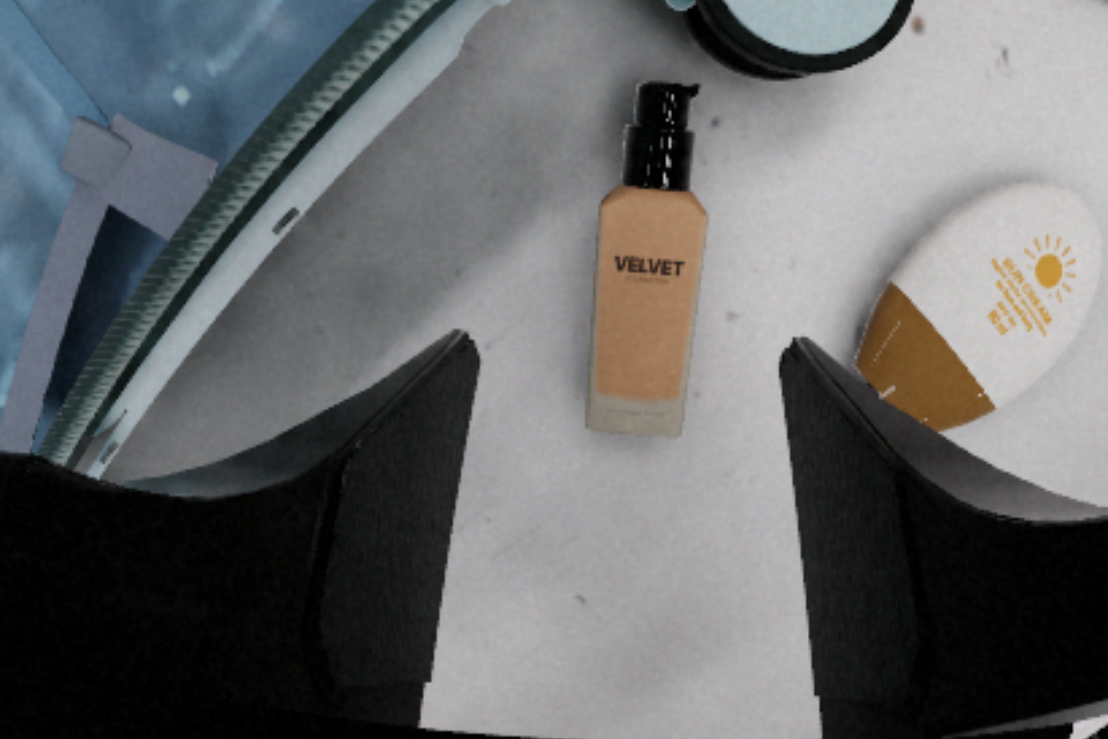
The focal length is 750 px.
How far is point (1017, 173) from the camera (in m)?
0.209
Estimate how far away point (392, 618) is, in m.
0.104
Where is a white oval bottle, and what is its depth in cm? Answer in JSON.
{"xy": [1031, 249], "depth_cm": 19.6}
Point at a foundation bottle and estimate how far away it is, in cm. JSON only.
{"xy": [669, 249], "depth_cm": 19.0}
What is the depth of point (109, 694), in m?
0.029
